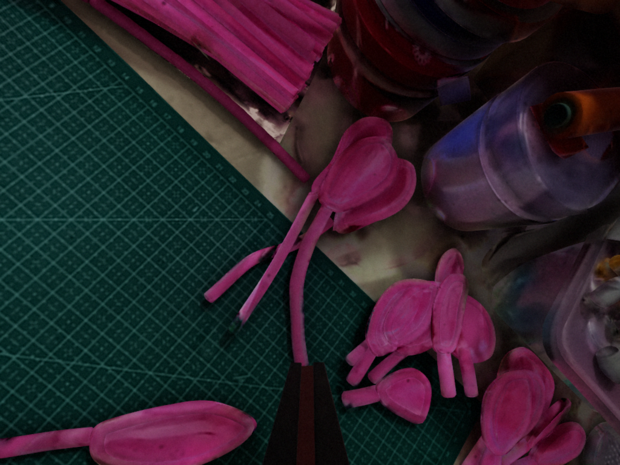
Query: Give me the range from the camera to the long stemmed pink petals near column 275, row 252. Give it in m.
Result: 0.222 meters.
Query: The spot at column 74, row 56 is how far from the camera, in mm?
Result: 207 millimeters.
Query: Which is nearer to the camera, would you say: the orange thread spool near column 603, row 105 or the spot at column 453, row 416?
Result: The orange thread spool near column 603, row 105.
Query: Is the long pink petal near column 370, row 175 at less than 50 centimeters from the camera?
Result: Yes.
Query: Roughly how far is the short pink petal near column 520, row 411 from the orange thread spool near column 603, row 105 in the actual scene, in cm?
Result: 19.1 centimeters.
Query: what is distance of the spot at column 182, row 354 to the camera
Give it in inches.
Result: 7.9 inches.
